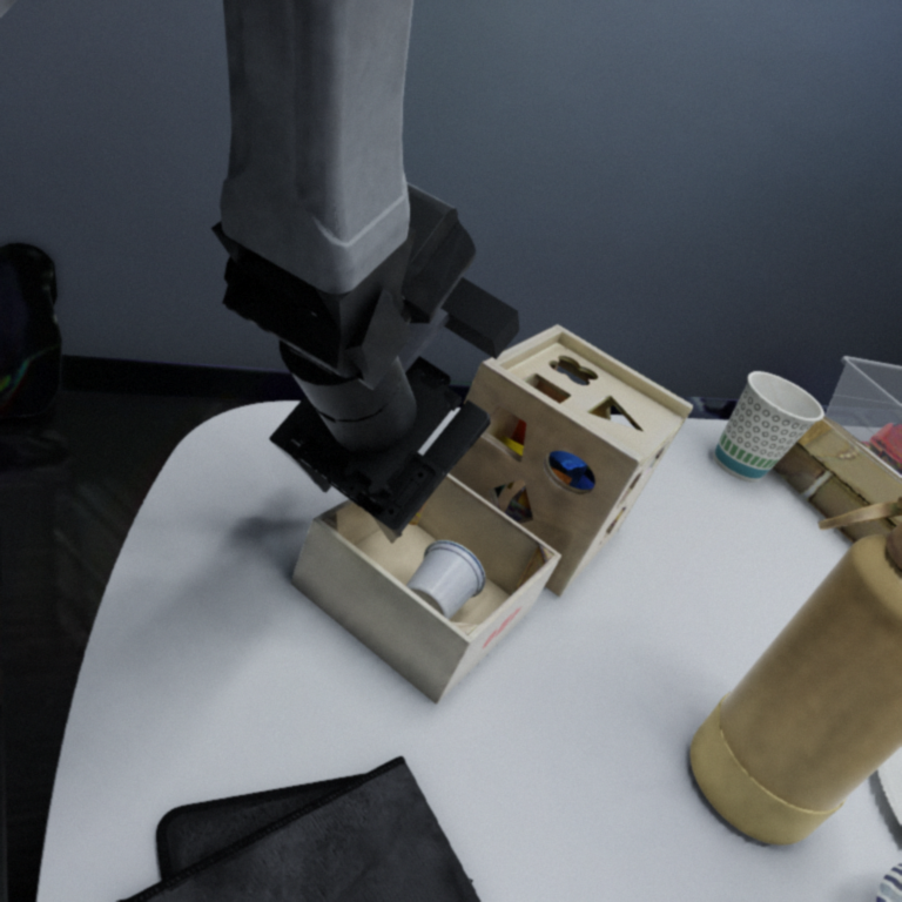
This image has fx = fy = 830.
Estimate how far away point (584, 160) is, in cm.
197.3
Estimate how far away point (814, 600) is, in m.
0.492
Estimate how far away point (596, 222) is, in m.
2.109
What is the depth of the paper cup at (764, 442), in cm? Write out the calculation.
Physical span ≈ 12.2 cm
Edge pixels: (747, 481), (791, 382)
Span in pixels = sqrt((791 - 747)^2 + (481 - 382)^2) = 108 px
Depth = focal length * physical span / span in pixels = 830 * 12.2 / 108 = 93.8 cm
